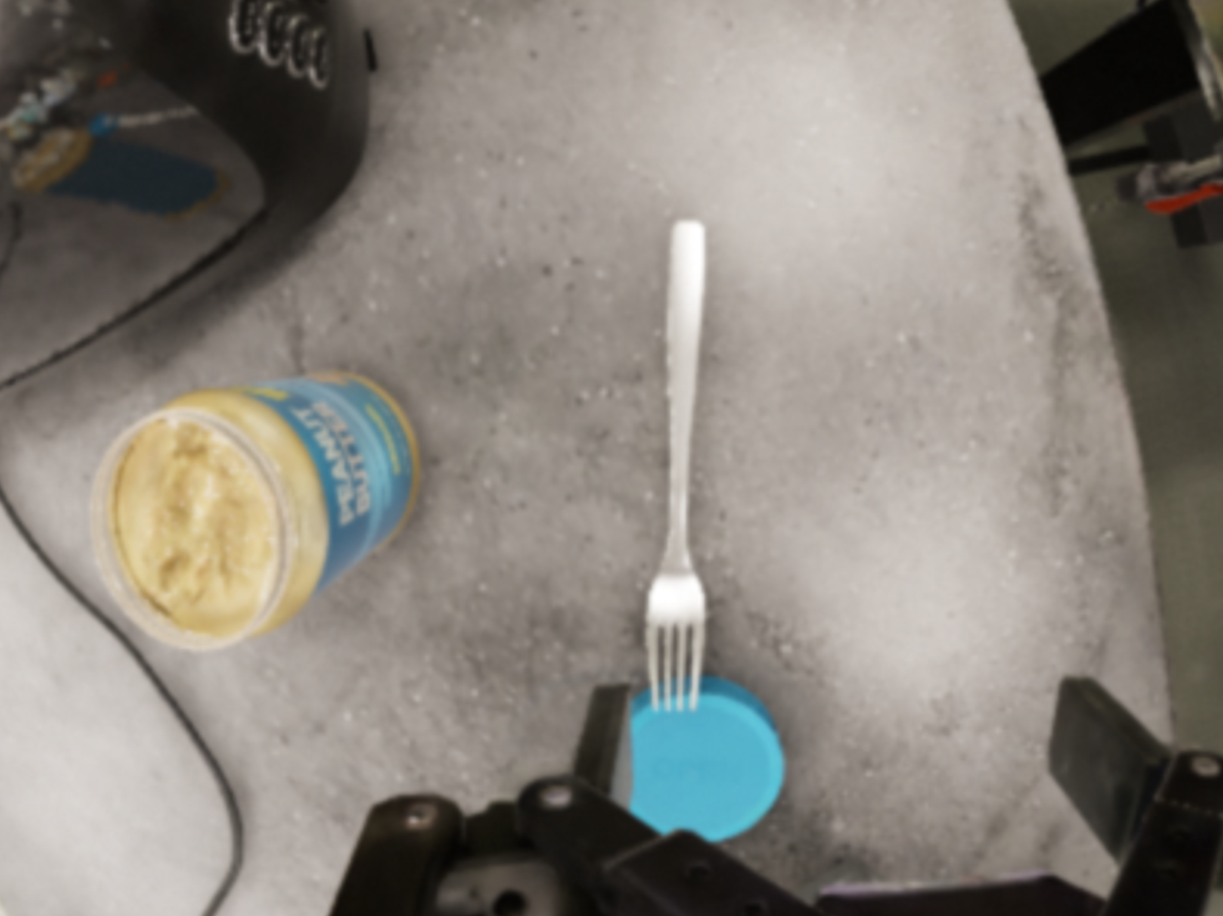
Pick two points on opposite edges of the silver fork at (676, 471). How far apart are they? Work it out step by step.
Physical span ≈ 15.5 cm
Edges: (675, 623), (678, 220)
Span in pixels = √((678 − 675)² + (623 − 220)²) = 403 px
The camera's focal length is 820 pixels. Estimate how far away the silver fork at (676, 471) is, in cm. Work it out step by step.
Distance = focal length × physical span ÷ span in pixels = 820 × 15.5 ÷ 403 = 31.5 cm
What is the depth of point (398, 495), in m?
0.277
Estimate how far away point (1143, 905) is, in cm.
7.7
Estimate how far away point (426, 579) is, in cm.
31.7
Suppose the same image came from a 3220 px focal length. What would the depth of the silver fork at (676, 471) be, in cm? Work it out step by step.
Distance = focal length × physical span ÷ span in pixels = 3220 × 15.5 ÷ 403 = 123.8 cm
